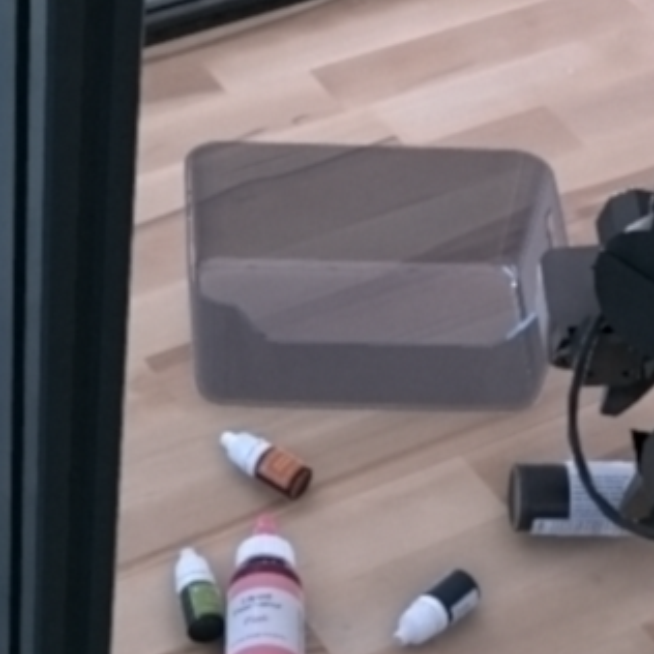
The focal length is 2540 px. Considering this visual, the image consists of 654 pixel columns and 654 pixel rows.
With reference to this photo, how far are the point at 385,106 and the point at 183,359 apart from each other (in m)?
0.25

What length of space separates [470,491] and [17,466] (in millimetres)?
759

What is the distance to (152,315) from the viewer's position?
135.2cm

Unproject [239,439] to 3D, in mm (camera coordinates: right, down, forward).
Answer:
(-44, 56, 1266)

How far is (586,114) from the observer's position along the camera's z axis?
1.51m

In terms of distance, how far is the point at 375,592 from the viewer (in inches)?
48.17

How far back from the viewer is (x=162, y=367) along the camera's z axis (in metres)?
1.32

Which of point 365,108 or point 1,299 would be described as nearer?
point 1,299

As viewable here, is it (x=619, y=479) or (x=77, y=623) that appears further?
(x=619, y=479)

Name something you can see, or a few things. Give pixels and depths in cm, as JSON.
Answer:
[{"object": "grey clear plastic bin", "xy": [359, 243], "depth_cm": 138.3}]

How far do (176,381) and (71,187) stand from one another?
849 mm

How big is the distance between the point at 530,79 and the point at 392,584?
0.42 m

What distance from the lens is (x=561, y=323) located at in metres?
1.12

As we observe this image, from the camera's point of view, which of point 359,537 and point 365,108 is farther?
point 365,108

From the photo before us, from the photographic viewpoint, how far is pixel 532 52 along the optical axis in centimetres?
155.5

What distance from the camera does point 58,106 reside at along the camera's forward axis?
1.493 feet

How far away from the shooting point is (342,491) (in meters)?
1.27

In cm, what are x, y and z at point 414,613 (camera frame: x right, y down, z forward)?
(4.1, 13.4, 119.3)
